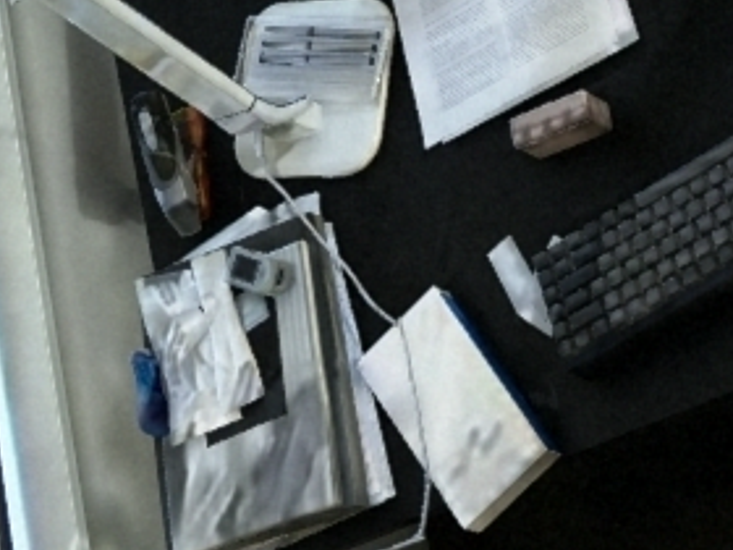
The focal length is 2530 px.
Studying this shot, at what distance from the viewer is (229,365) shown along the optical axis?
93.93 inches

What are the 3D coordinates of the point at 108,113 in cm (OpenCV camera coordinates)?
(-28.5, -17.8, 281.1)

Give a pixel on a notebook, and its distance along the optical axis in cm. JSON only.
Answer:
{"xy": [352, 462], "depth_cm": 231.8}

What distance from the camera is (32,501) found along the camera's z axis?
8.258ft

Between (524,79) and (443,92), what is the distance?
0.299ft

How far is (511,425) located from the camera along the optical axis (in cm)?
223.8

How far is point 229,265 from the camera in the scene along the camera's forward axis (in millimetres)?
2391

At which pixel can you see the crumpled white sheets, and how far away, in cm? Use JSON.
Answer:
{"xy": [158, 299], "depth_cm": 246.9}

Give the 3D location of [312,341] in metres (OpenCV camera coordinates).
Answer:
(-0.050, 0.062, 2.357)

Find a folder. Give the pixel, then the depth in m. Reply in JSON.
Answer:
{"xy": [255, 483], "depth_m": 2.363}

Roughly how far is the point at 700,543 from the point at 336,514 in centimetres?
75.8

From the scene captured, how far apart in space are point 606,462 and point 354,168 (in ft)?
2.38

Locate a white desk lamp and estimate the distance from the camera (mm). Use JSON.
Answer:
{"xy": [331, 132], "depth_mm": 2445}

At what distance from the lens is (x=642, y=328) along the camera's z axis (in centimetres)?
216.0

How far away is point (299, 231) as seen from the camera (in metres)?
2.41

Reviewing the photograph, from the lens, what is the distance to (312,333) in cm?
235.9

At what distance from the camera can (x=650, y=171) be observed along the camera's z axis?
7.359 ft

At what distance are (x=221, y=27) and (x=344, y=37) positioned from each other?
18.0 cm
